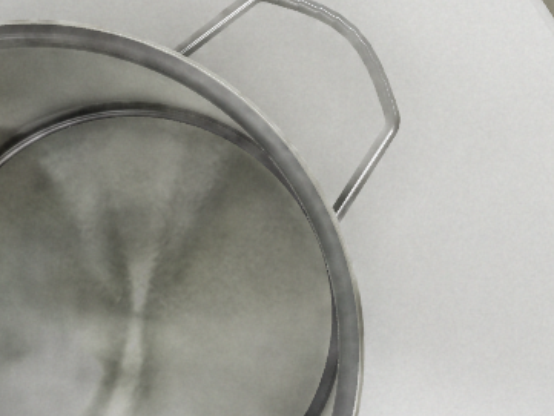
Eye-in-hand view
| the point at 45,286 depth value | 0.225 meters. |
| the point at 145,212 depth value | 0.223 meters. |
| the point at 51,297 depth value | 0.224 meters. |
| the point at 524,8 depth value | 0.219 meters. |
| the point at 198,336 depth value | 0.222 meters. |
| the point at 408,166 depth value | 0.220 meters. |
